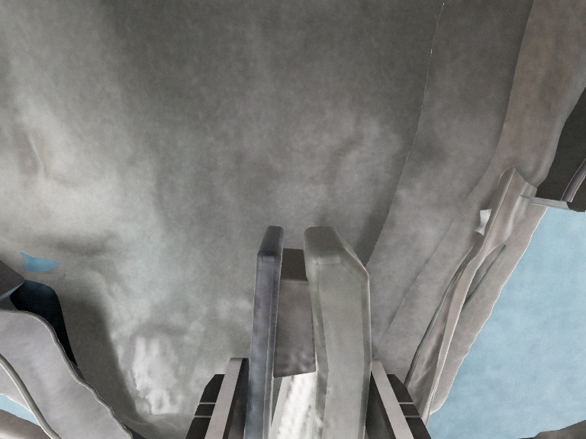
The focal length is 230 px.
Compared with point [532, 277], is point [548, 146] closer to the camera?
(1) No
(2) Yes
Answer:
2
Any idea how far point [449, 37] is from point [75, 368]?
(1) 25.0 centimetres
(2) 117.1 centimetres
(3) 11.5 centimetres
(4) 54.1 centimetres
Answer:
1
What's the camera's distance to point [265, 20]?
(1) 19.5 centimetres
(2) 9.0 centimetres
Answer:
2
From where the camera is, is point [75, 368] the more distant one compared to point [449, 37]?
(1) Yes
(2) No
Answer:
1
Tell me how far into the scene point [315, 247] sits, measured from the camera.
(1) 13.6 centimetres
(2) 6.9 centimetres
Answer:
2
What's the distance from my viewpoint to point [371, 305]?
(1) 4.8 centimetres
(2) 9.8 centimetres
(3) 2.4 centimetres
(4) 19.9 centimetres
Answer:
2
